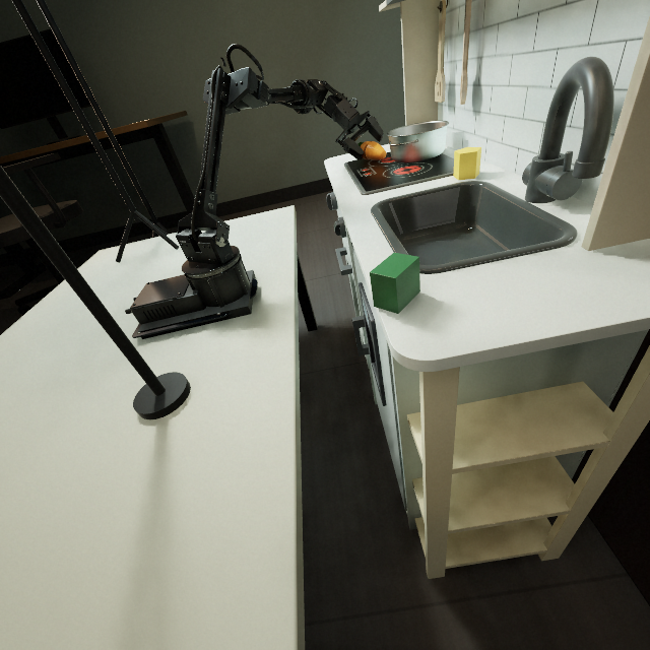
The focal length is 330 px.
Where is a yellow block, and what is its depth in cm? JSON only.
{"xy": [467, 170], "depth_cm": 51.4}
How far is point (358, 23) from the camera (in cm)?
203.0
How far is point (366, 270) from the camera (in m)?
0.356
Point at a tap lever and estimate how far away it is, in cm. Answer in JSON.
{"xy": [565, 187], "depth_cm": 36.5}
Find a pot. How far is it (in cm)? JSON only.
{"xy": [412, 144], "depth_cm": 62.4}
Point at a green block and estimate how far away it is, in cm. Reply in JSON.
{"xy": [400, 288], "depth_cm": 27.4}
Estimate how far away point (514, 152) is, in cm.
49.3
